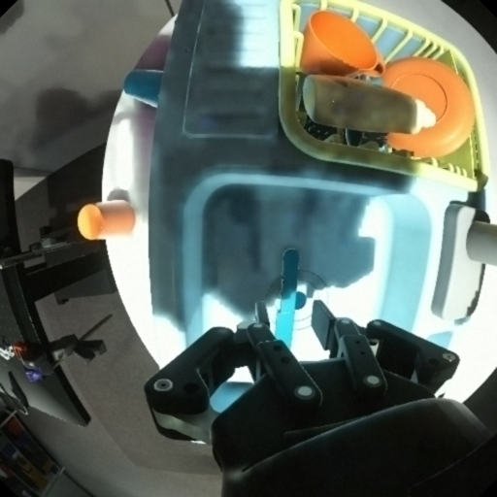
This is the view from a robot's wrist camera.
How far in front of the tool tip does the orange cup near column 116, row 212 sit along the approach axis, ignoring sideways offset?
0.036 metres or so.
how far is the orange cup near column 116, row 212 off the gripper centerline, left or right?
I'd say 0.149 metres left.
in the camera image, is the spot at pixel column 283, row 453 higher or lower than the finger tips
The spot at pixel column 283, row 453 is lower in the camera image.
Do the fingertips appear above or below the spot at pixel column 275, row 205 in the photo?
The fingertips appear below the spot at pixel column 275, row 205 in the photo.
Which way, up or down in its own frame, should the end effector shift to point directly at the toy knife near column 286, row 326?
Move the gripper down.
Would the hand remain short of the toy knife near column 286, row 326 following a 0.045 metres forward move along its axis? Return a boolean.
False
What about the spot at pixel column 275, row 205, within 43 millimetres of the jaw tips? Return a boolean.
False
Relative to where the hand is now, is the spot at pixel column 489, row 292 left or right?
Right, judging by the image.
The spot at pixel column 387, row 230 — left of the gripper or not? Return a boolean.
False
